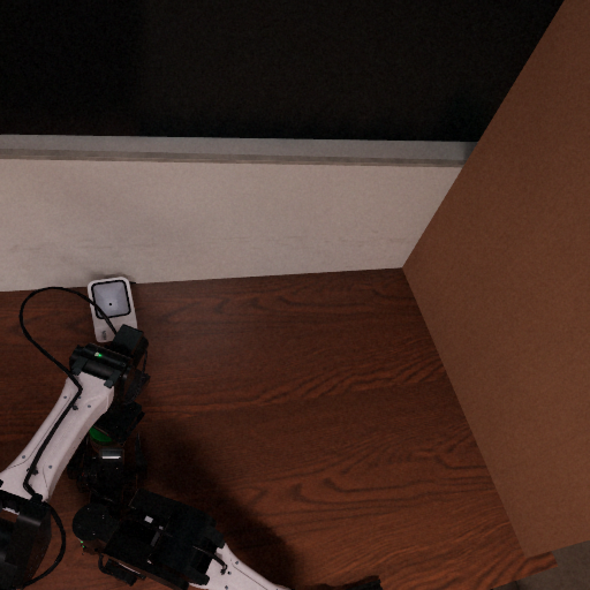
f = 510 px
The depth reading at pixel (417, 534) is 107 cm.
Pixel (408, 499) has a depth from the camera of 111 cm.
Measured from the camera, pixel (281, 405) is 116 cm away.
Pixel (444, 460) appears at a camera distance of 118 cm.
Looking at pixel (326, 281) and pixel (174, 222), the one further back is pixel (326, 281).
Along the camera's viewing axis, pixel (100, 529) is 80 cm out.
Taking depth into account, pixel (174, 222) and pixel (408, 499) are 78 cm apart.
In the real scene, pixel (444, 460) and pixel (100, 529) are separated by 75 cm, point to point.
